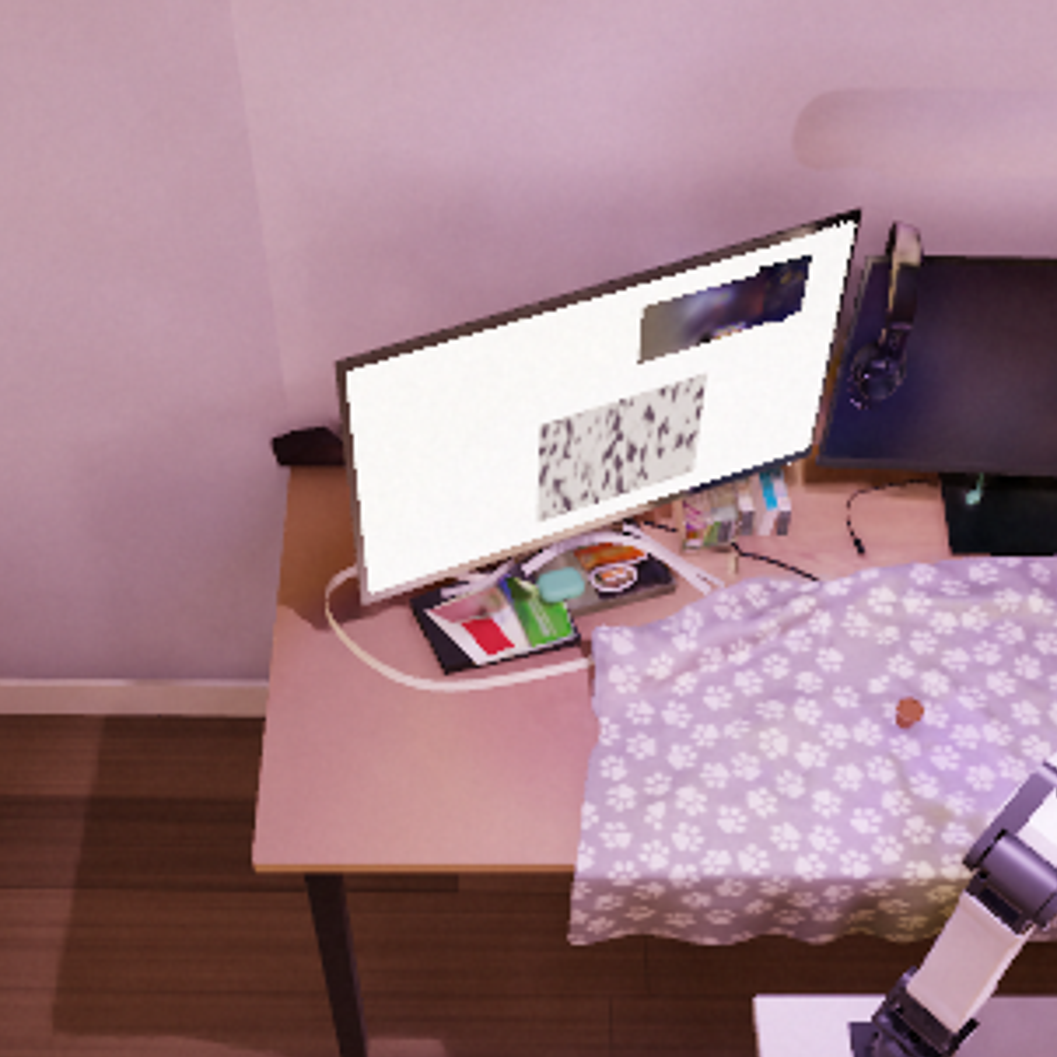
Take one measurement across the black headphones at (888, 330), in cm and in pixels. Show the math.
Real size ≈ 20.8 cm
Opposite edges: (870, 398), (916, 231)
Size in the image = sqrt((916 - 870)^2 + (398 - 231)^2) = 173 px
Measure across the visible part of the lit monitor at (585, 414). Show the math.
Real size ≈ 61.5 cm
Opposite edges: (346, 484), (836, 341)
Size in the image = sqrt((836 - 346)^2 + (484 - 341)^2) = 510 px
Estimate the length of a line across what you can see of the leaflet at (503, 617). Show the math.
Real size ≈ 14.5 cm
Opposite edges: (448, 634), (555, 602)
Size in the image = sqrt((555 - 448)^2 + (634 - 602)^2) = 112 px
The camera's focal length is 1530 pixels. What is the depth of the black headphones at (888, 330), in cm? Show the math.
Distance = focal length * real size / size in the image = 1530 * 20.8 / 173 = 184.0 cm
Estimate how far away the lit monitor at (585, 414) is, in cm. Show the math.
Distance = focal length * real size / size in the image = 1530 * 61.5 / 510 = 184.5 cm
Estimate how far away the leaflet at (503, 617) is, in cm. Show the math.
Distance = focal length * real size / size in the image = 1530 * 14.5 / 112 = 198.1 cm
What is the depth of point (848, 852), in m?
1.771
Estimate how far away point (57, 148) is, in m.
1.766
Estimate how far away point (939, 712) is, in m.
1.887
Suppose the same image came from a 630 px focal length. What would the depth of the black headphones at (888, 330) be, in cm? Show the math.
Distance = focal length * real size / size in the image = 630 * 20.8 / 173 = 75.7 cm
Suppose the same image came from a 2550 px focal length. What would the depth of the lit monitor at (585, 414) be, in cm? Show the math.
Distance = focal length * real size / size in the image = 2550 * 61.5 / 510 = 307.5 cm
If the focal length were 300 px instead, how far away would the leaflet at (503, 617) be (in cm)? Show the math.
Distance = focal length * real size / size in the image = 300 * 14.5 / 112 = 38.8 cm
